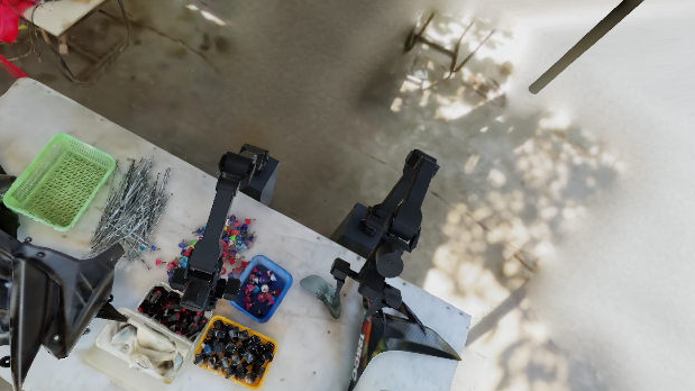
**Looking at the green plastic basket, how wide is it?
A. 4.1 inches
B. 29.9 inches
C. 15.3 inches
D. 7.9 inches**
D

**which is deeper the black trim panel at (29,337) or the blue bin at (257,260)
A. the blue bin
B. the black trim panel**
A

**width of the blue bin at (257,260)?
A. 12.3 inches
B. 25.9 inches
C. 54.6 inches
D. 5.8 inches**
D

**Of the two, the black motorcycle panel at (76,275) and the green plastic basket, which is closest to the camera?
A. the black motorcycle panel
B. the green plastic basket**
A

